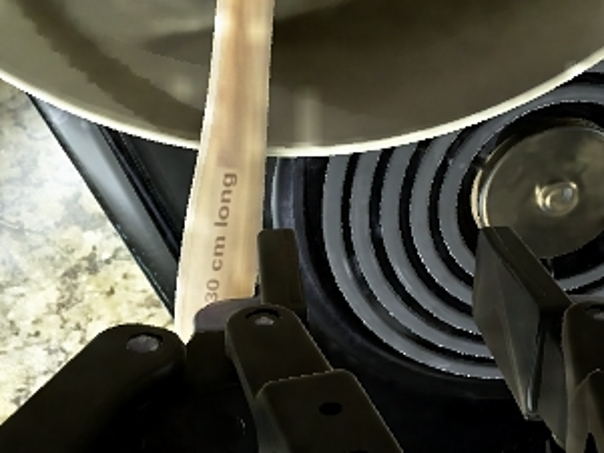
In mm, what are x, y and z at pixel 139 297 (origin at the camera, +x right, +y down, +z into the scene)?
(-82, 35, 403)

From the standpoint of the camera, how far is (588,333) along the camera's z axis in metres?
0.123

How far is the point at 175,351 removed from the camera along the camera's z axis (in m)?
0.116

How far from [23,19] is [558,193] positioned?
0.706ft

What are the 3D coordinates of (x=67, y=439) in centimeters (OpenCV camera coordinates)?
(-2.8, 2.5, 9.7)

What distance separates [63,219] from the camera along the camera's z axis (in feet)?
1.225

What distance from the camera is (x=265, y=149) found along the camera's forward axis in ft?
0.738

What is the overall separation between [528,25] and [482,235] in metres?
0.110

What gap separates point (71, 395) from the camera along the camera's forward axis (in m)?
0.105

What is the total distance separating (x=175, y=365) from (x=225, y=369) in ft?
0.033

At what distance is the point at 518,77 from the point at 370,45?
0.053 m

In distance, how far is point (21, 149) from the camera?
35.2 centimetres

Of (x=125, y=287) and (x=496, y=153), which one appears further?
(x=125, y=287)

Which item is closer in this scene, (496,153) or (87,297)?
(496,153)

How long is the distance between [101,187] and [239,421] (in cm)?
19.4

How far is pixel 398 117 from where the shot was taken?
0.779ft

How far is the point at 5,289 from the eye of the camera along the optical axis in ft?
1.276

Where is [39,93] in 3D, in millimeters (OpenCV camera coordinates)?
(-71, -36, 210)

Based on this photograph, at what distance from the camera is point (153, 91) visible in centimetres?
23.5

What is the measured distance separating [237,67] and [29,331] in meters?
0.246
